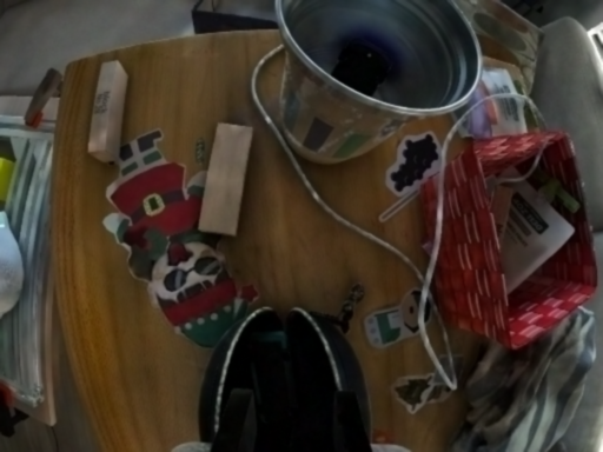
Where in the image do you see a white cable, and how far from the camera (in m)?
[425, 291], 0.134 m

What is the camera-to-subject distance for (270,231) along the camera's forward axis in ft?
0.687

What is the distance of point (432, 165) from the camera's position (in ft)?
0.777

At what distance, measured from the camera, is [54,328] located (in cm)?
38.8

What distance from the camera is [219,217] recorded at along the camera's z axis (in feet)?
0.623

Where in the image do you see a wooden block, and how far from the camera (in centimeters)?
(229, 192), 19.2 centimeters

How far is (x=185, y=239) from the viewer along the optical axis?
0.199m

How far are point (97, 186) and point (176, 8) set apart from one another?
3.508 feet

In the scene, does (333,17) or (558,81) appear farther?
(558,81)

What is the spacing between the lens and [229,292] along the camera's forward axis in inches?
7.90

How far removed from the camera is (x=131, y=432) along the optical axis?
0.176 metres

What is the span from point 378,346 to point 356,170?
0.450 ft

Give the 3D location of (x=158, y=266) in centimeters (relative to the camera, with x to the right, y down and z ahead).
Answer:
(-10.0, 2.8, 19.4)

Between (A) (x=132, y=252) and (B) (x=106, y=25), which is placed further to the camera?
(B) (x=106, y=25)

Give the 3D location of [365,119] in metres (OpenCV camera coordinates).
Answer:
(0.027, -0.045, 0.121)

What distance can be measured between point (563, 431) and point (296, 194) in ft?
1.228

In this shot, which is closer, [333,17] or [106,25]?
[333,17]

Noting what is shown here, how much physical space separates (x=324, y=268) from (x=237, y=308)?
0.222ft

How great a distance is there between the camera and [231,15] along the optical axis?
0.709 m
